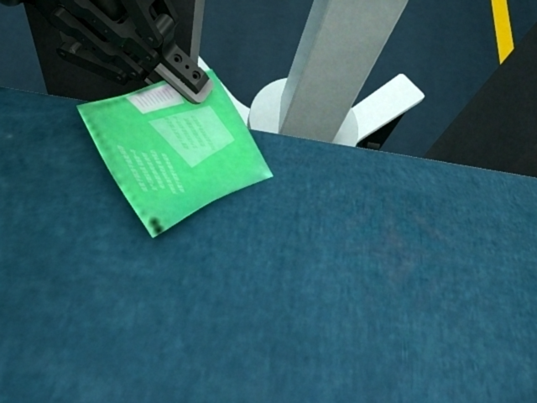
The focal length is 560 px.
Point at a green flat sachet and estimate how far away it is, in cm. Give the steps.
Pixel: (179, 139)
Opposite edges: (146, 87), (206, 203)
Size in pixels = √((206 − 146)² + (203 − 87)²) = 131 px
True size ≈ 9.0 cm
Depth = focal length × true size / size in pixels = 560 × 9.0 / 131 = 38.5 cm
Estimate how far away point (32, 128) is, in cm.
36.8
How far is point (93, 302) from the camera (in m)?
0.326
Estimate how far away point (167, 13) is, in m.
0.351
